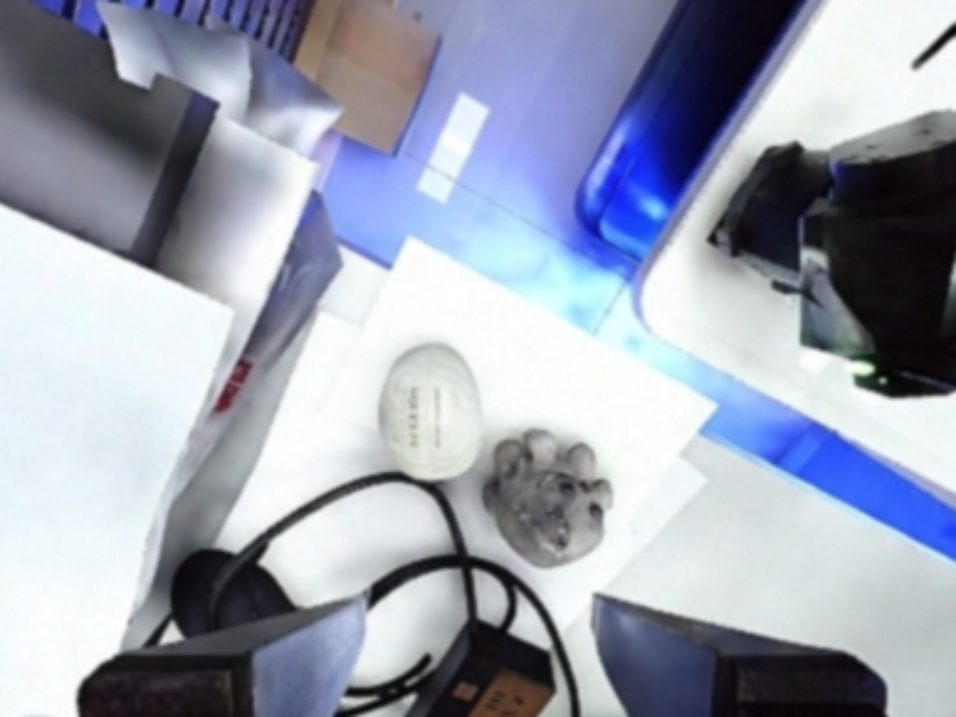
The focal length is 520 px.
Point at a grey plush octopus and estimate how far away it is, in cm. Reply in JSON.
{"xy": [542, 498], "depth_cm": 27.9}
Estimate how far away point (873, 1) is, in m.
0.25
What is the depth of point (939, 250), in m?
0.14
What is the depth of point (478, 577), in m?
0.36
